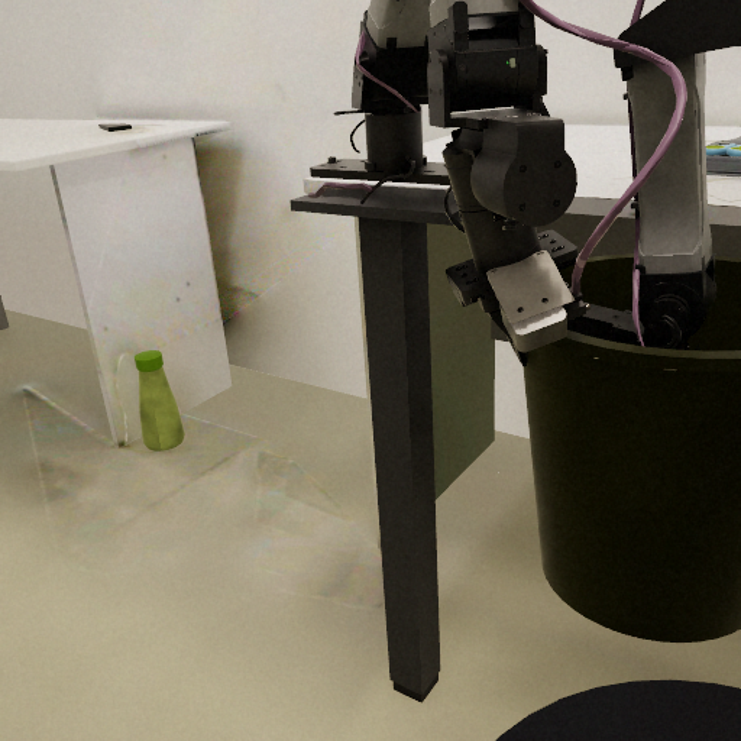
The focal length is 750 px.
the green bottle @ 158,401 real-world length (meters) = 0.20
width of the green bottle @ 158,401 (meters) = 0.09
